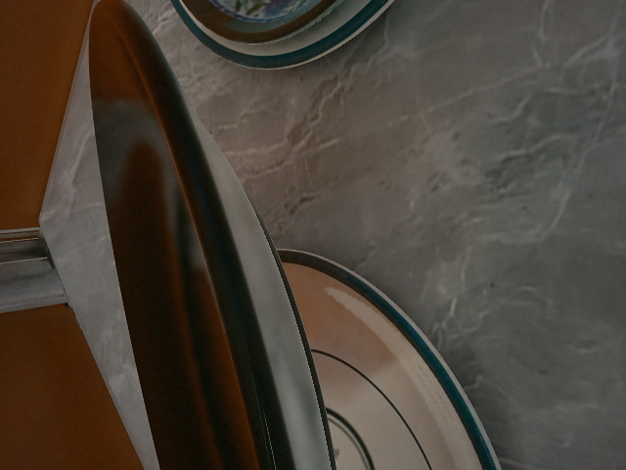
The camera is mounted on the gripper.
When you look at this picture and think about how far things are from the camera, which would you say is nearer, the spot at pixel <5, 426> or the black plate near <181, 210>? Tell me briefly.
The black plate near <181, 210> is the nearer one.
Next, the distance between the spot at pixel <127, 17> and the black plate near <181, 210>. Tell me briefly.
approx 6.3 centimeters
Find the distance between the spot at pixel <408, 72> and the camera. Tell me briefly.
Maybe 20.1 centimeters.
